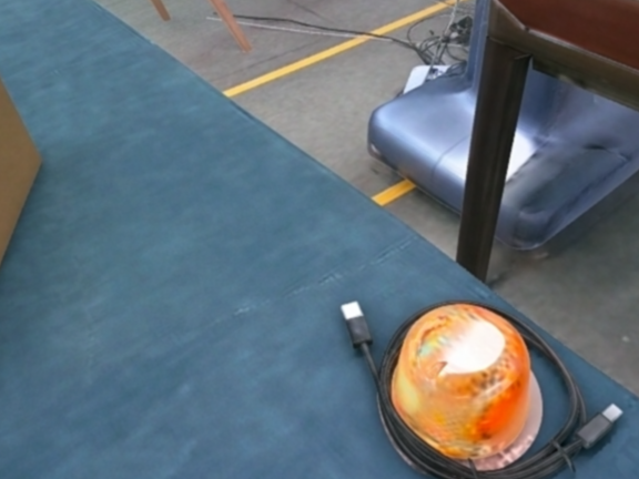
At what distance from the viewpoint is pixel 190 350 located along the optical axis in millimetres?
350

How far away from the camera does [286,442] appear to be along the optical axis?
0.301 meters

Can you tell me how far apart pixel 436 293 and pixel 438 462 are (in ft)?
0.393

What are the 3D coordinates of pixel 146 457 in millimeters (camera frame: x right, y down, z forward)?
(-94, 119, 303)

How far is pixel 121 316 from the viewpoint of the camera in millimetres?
374

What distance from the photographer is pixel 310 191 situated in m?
0.449

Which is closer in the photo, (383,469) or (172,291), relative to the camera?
(383,469)

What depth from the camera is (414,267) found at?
38.2 centimetres

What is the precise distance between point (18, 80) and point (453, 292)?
52.8 centimetres

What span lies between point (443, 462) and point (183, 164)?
33.2 cm

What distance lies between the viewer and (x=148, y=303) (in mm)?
380

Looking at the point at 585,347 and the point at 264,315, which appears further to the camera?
the point at 585,347

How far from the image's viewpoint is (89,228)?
43.9 cm

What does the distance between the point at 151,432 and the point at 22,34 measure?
592 mm

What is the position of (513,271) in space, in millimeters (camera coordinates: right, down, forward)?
(477, 78, 1334)

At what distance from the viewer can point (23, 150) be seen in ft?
1.559

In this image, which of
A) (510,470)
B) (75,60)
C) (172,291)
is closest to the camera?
(510,470)
